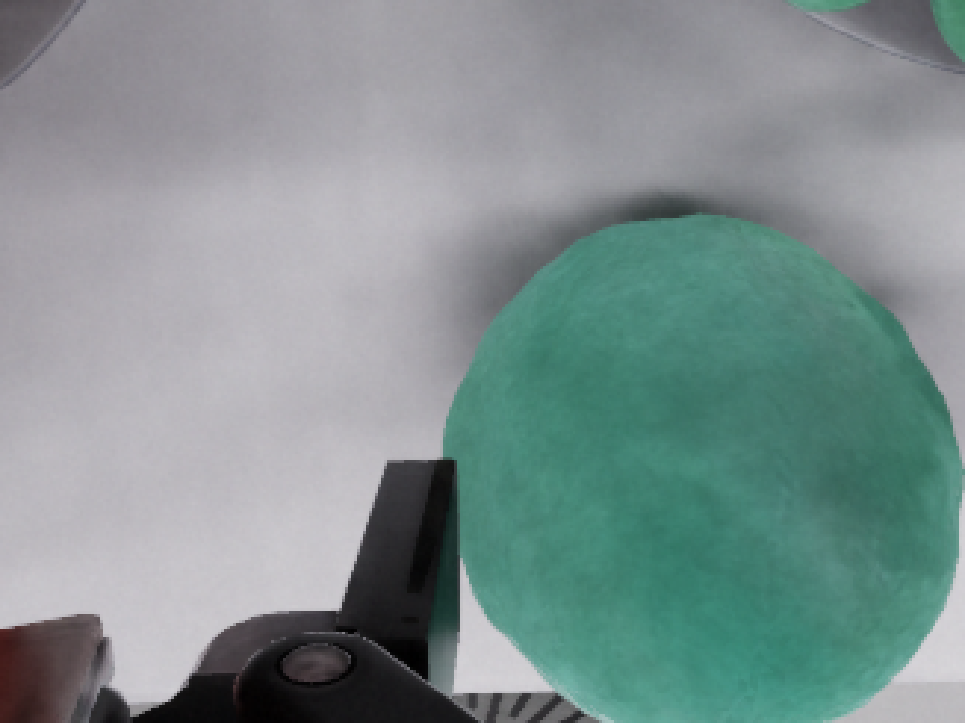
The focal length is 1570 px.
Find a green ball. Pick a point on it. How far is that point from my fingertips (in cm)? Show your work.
Where the fingertips would meet: pixel (863, 491), depth ≈ 17.0 cm
Green ball: pixel (665, 500), depth ≈ 17.4 cm
Forward = object depth - fingertip depth = 17.4 - 17.0 = 0.4 cm
Right of the fingertips ≈ -2.1 cm
Down from the fingertips ≈ 0.1 cm
Straight-line distance = √(forward² + right² + down²) = √(0.4² + (-2.1)² + 0.1²) = 2.1 cm
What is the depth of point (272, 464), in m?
0.24
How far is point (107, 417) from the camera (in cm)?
24.0
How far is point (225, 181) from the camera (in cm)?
21.6
